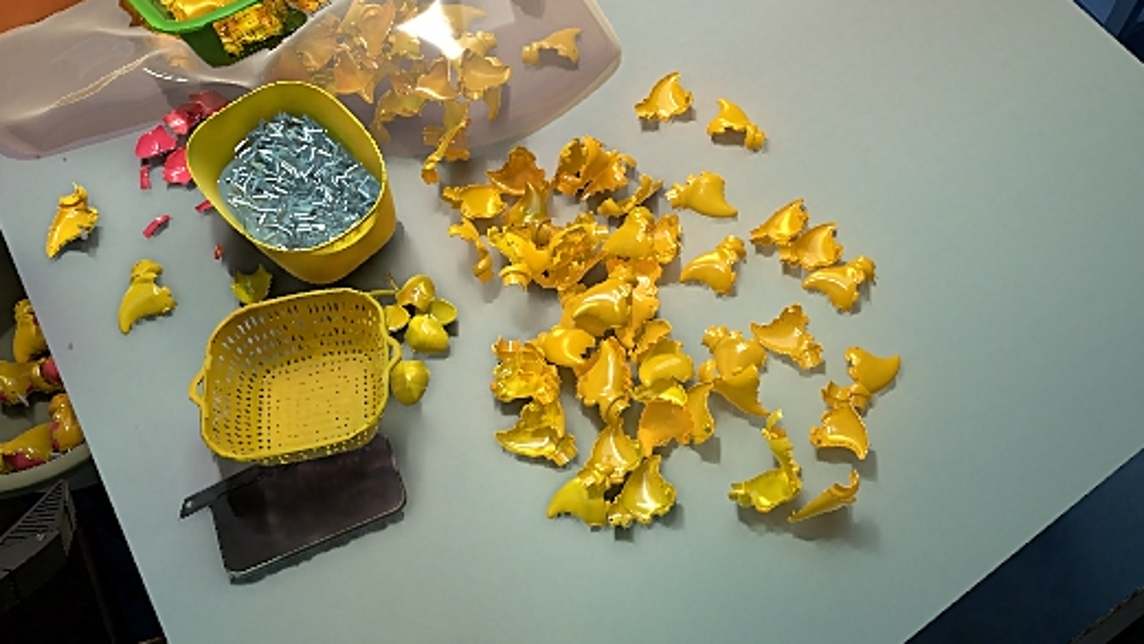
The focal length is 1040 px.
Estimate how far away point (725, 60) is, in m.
1.26
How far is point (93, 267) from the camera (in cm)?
109.0
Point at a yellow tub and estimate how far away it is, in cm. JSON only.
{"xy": [214, 132], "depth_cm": 108.3}
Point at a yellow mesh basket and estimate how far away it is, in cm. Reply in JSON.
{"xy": [295, 412], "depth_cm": 100.9}
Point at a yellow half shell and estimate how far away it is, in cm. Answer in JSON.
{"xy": [80, 225], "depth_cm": 108.4}
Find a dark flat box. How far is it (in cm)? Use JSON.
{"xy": [304, 493], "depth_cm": 96.5}
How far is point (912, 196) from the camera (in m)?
1.17
